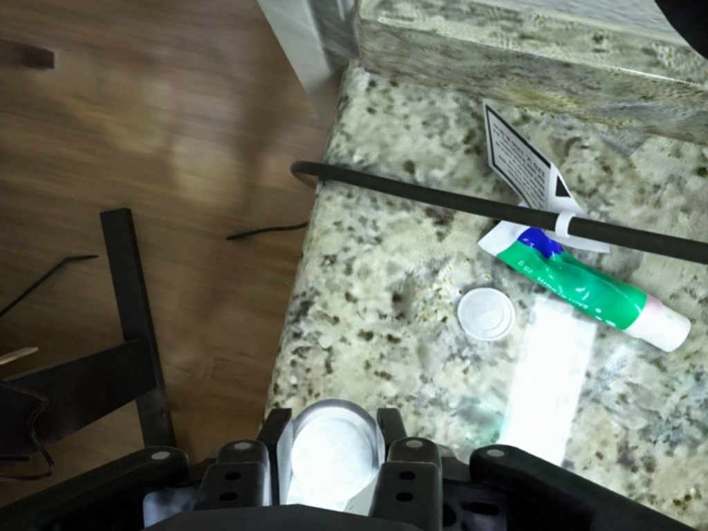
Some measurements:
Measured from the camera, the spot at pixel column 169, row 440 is 45 inches away.
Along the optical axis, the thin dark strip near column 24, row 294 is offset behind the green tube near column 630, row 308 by 35 inches.
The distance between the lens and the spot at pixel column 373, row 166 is 13 inches.
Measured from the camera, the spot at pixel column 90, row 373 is 36 inches away.
